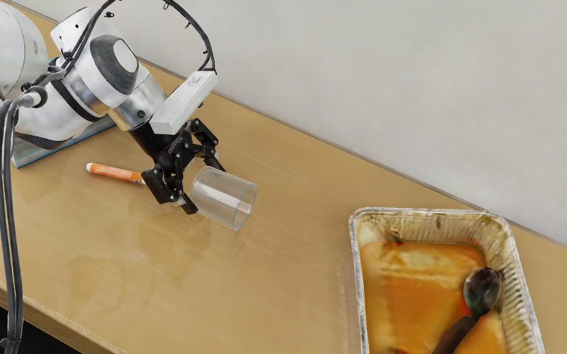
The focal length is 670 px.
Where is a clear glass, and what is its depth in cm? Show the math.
Pixel: (229, 207)
Endpoints: (211, 219), (231, 174)
Size in the image = √((231 − 211)² + (219 − 174)²) = 49 px
Physical size ≈ 7.8 cm
Distance from the camera = focal length × physical size ÷ size in the image = 670 × 7.8 ÷ 49 = 106.7 cm
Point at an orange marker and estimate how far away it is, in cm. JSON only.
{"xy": [131, 175], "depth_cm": 114.1}
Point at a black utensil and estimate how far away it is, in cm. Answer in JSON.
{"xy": [488, 290], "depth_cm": 105.8}
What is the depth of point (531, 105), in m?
1.03
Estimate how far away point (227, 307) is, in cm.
101.4
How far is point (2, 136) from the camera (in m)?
0.48
